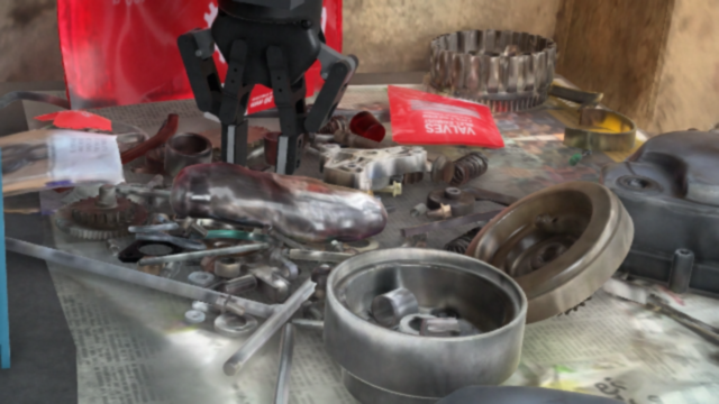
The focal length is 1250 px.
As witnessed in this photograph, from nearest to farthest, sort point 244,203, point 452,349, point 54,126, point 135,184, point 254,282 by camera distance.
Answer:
point 452,349, point 254,282, point 244,203, point 135,184, point 54,126

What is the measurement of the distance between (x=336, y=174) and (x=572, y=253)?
0.752 ft

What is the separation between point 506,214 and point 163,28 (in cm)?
37.2

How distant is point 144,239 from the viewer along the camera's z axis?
0.844 meters

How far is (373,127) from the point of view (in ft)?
3.516

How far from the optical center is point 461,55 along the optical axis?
1173mm

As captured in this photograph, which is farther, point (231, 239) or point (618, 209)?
point (231, 239)

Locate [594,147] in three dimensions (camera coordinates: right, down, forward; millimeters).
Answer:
(208, -48, 1109)

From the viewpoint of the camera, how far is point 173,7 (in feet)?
3.437

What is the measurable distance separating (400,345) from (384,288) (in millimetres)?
96

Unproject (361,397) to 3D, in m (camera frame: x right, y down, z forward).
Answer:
(0.001, 0.108, 0.690)

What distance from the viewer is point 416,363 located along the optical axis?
65.1cm

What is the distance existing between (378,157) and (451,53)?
0.272 m

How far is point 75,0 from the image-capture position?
3.214 feet

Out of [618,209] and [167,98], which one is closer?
[618,209]

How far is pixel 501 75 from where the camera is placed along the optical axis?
1171 mm

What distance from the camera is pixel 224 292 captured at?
0.789 m
